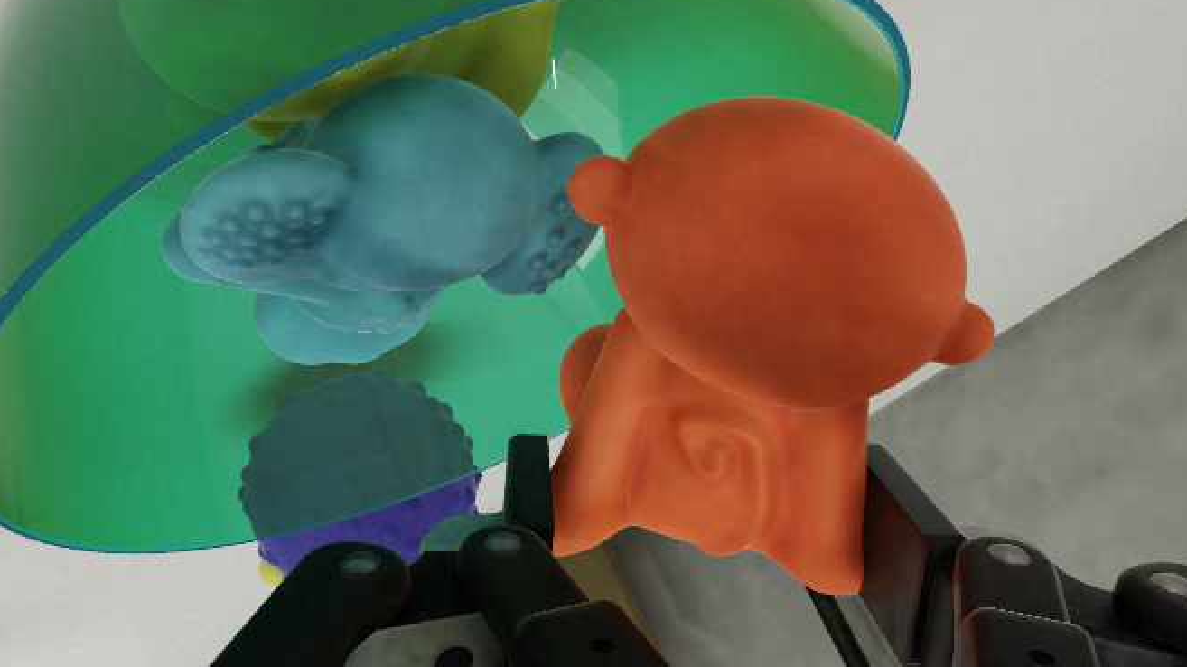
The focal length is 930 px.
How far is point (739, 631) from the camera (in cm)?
142.8
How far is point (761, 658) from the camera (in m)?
1.402
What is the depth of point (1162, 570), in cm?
12.1
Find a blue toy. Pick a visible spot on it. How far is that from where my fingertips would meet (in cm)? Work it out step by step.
Where the fingertips would meet: pixel (688, 477), depth ≈ 17.3 cm
Blue toy: pixel (331, 223), depth ≈ 13.8 cm
Forward = object depth − fingertip depth = 13.8 − 17.3 = -3.5 cm
Right of the fingertips ≈ -5.9 cm
Down from the fingertips ≈ -4.1 cm
Distance = √(forward² + right² + down²) = √((-3.5)² + (-5.9)² + (-4.1)²) = 8.0 cm
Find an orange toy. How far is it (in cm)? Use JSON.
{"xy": [692, 391], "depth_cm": 14.6}
